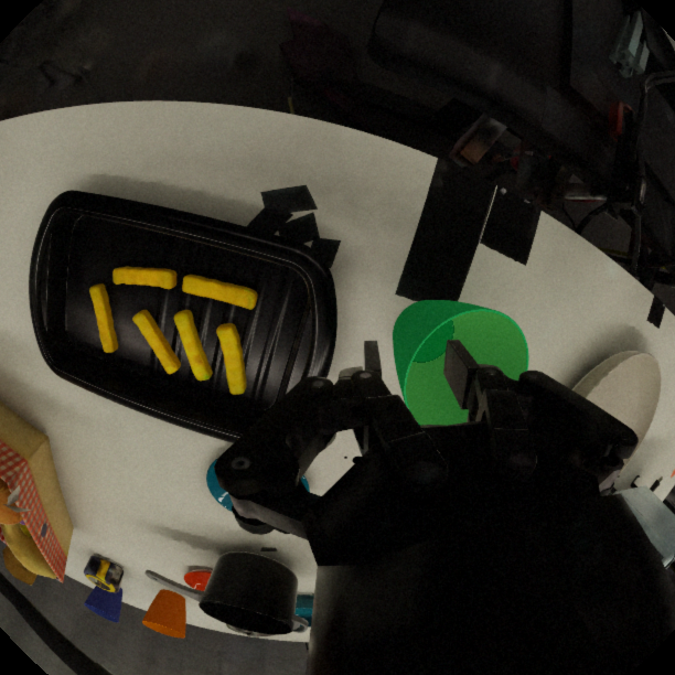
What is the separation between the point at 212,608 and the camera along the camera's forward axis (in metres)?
0.259

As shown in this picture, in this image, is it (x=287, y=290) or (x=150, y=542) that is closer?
(x=287, y=290)

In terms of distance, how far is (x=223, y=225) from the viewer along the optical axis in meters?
0.164

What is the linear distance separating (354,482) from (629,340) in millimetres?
393

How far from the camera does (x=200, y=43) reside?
0.639m

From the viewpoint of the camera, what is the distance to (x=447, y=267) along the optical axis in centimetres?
21.1

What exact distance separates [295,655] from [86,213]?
115.9 cm

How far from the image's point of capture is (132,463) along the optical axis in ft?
0.830

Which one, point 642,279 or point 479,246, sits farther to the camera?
point 642,279

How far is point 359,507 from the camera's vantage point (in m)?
0.064

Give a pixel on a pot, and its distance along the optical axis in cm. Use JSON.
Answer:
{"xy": [239, 576], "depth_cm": 25.8}

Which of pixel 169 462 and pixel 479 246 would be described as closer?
pixel 479 246

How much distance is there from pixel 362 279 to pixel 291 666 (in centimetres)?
110.5

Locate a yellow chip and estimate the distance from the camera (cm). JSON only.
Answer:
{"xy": [238, 385], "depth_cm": 21.5}

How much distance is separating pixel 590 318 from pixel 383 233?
0.233 metres

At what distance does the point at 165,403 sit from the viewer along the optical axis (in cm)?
20.4

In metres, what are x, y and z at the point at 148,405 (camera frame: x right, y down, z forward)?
(-0.142, 0.051, 0.197)

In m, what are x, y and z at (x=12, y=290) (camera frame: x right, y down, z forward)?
(-0.325, -0.046, 0.181)

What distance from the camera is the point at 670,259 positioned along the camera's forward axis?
18.6 centimetres
